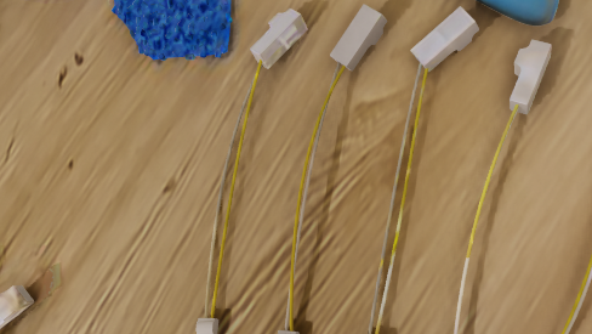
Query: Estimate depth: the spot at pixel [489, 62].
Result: Approximately 25 centimeters.
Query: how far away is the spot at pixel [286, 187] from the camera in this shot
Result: Approximately 26 centimeters.
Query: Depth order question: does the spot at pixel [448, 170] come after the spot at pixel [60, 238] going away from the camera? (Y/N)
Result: N.
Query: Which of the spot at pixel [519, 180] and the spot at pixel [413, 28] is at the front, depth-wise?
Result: The spot at pixel [519, 180].
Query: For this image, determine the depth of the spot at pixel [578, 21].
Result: Approximately 24 centimeters.
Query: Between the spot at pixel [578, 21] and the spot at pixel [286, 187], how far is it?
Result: Approximately 13 centimeters.
